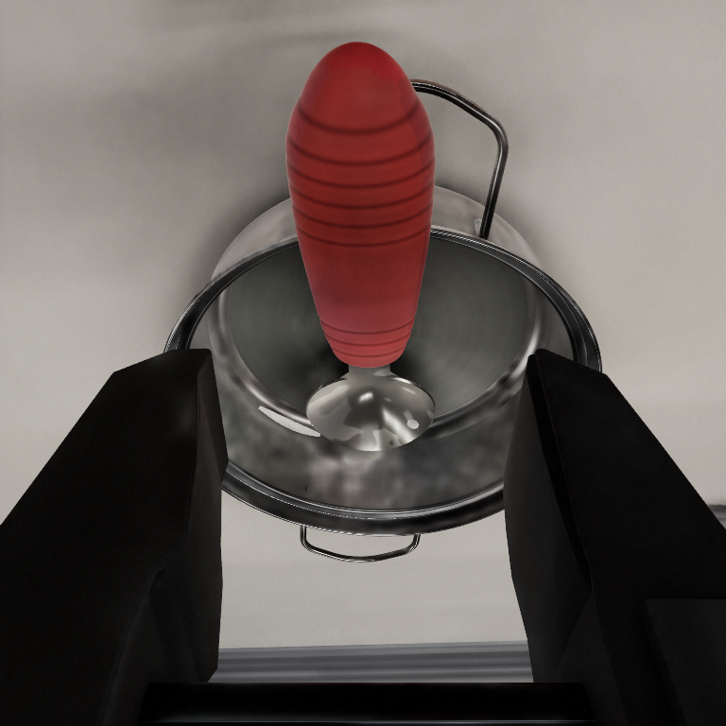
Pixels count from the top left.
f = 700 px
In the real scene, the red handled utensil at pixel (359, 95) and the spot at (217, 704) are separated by 0.069 meters, point to point.
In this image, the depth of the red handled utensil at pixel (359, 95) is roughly 0.087 meters.
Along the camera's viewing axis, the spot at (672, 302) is 0.177 meters out.
